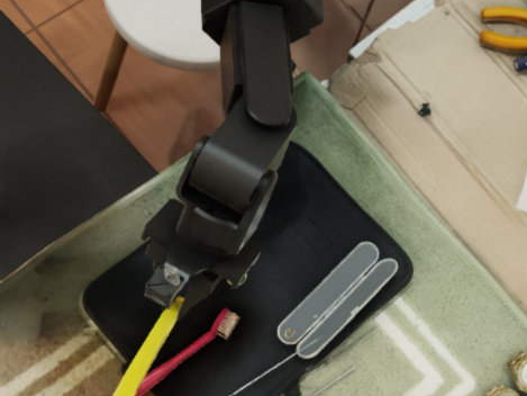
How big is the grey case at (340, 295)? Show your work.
Physical size ≈ 13.8 cm
Endpoints: (293, 345), (378, 257)
Size in the image = √((378 − 293)² + (345 − 257)²) = 122 px
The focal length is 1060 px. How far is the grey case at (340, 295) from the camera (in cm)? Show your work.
Depth = focal length × physical size / size in the image = 1060 × 13.8 / 122 = 119.9 cm
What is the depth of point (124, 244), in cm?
113.7
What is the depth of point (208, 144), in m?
0.932
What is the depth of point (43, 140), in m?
1.788
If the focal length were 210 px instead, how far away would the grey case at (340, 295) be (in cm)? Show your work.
Depth = focal length × physical size / size in the image = 210 × 13.8 / 122 = 23.8 cm
